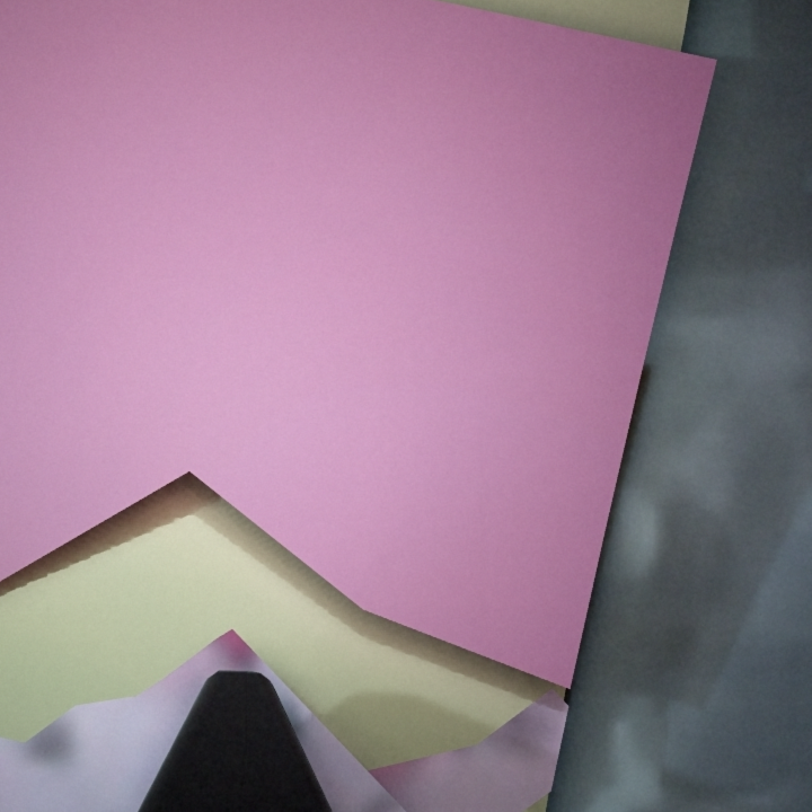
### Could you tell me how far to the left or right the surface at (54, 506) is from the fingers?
0.6 in to the left.

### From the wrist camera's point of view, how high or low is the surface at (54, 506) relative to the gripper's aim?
0.5 in up.

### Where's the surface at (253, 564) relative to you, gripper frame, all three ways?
0.0 in to the right, 0.3 in up, 0.5 in forward.

